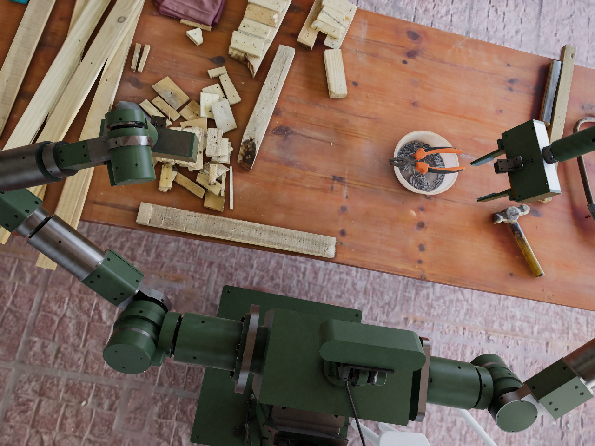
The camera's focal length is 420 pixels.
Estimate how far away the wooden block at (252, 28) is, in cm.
105.6
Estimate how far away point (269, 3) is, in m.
1.14
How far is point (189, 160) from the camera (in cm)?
77.1
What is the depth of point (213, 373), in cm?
141.2
